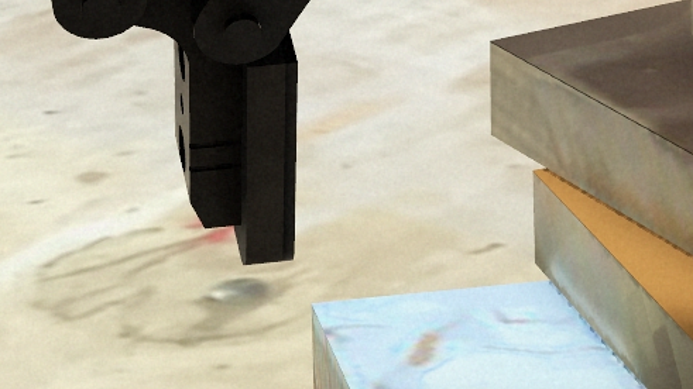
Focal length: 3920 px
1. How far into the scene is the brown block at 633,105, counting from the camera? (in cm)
~69.7 cm.
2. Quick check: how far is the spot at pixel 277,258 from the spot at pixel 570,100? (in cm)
~18.9 cm.
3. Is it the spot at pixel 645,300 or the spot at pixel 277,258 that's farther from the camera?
The spot at pixel 645,300.
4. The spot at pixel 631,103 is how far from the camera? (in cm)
~69.8 cm.
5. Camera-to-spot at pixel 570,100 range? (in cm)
~70.8 cm.
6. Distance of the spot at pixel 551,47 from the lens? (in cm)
~72.6 cm.
